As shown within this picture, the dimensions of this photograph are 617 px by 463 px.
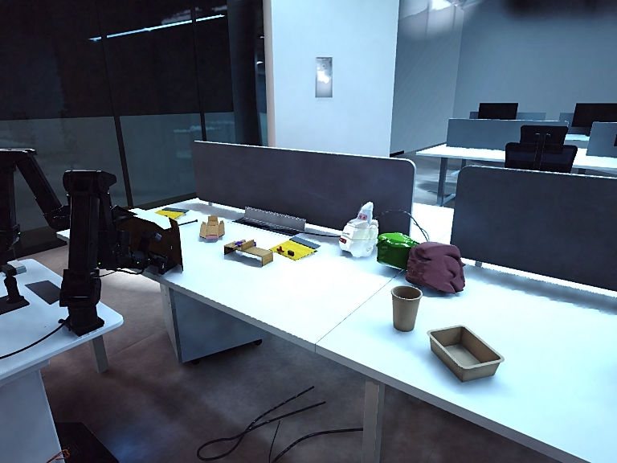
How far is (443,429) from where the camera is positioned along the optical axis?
160.5 centimetres

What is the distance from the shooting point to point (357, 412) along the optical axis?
1.693m

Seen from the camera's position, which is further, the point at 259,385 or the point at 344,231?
the point at 259,385

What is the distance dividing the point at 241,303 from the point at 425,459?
3.254 ft

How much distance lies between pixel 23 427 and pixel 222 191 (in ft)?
4.171

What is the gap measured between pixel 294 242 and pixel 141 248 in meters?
0.559

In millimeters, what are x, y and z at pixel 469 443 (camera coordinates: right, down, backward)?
(643, 845, -1541)

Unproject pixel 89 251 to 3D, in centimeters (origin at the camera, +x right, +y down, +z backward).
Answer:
(-54.6, 4.9, -96.1)

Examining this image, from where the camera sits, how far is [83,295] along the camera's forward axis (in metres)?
0.955

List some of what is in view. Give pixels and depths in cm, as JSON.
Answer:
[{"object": "tray", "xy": [463, 350], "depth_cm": 88.9}, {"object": "shelf", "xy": [268, 257], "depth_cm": 136.4}, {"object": "paper cup", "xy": [408, 307], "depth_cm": 93.3}, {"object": "plastic food bag", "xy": [353, 234], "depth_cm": 139.9}, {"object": "maroon cloth", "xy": [439, 262], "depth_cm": 116.0}, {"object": "green packet", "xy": [394, 249], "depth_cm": 125.4}]

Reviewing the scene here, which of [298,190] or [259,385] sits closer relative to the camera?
[298,190]

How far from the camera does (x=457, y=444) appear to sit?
153.7 cm

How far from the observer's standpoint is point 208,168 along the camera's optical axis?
80.35 inches

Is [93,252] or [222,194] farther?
[222,194]

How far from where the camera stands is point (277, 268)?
1328 mm

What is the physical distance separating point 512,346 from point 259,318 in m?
0.621

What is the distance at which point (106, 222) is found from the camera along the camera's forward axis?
107.9 cm

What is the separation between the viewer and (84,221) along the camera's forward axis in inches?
37.99
